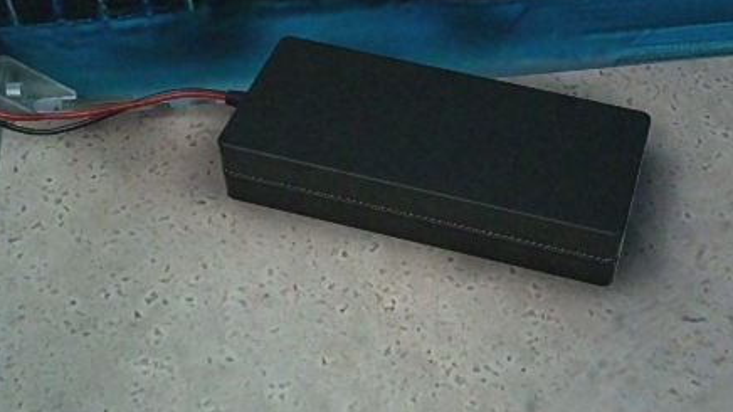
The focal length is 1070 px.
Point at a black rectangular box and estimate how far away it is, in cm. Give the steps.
Location: (575, 170)
Edges: (235, 109), (632, 201)
Span in the image = sqrt((632 - 235)^2 + (201 - 109)^2) = 408 px
Real span ≈ 14.2 cm
Depth = focal length * real span / span in the image = 1070 * 14.2 / 408 = 37.2 cm
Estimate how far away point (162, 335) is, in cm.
34.7
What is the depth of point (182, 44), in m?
0.48
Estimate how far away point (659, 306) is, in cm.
36.6
